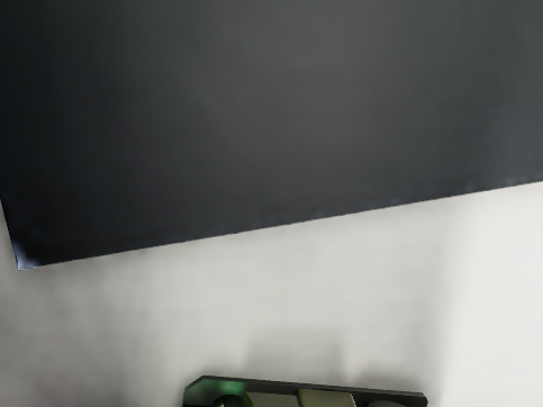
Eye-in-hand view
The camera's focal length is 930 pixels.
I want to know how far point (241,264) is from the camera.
Around 168 millimeters.
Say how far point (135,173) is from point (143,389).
Around 46 millimeters.
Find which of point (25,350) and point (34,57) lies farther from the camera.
Point (25,350).
